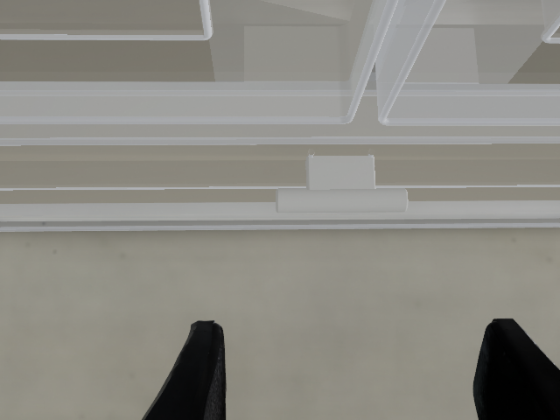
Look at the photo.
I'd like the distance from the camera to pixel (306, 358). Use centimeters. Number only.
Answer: 23.9
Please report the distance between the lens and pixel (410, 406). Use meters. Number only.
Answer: 0.236
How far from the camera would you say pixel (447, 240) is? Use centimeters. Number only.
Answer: 25.2
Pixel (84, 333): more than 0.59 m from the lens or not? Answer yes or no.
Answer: No.
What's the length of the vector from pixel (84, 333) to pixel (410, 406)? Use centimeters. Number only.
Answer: 12.3
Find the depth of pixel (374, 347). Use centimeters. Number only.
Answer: 24.1
